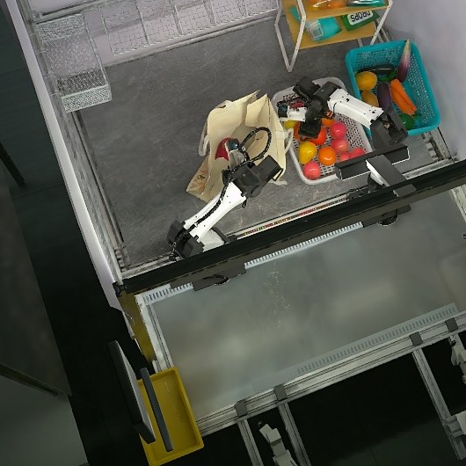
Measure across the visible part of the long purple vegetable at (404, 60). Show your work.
Actual size ≈ 16.0 cm
Edge pixels: (400, 82), (409, 37)
Apparent size = √((409 − 400)² + (82 − 37)²) = 46 px
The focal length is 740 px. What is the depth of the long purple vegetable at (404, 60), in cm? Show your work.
Depth = focal length × actual size / apparent size = 740 × 16.0 / 46 = 257.4 cm
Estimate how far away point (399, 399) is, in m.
3.12
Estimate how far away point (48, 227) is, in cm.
319.3
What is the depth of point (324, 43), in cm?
254.8
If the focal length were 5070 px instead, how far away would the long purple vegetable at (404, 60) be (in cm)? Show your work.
Depth = focal length × actual size / apparent size = 5070 × 16.0 / 46 = 1763.5 cm
